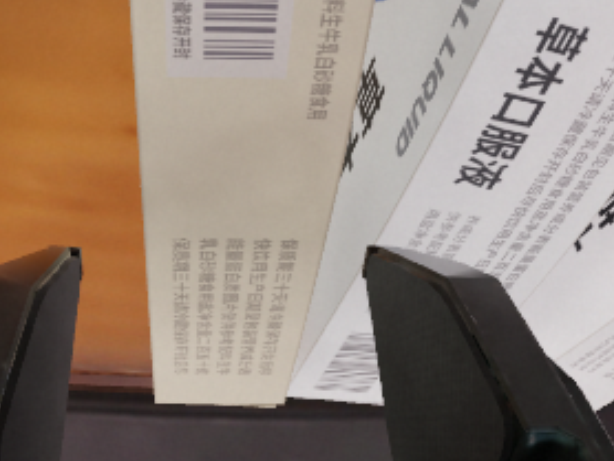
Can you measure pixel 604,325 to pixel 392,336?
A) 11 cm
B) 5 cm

A)

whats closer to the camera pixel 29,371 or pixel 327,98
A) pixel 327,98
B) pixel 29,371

B)

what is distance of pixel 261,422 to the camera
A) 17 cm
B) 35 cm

B)

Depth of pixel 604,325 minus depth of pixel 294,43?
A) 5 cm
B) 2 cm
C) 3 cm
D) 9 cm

D)

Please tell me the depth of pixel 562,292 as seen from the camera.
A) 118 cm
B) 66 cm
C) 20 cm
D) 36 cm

C)

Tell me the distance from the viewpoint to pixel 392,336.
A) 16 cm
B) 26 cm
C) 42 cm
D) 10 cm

D)

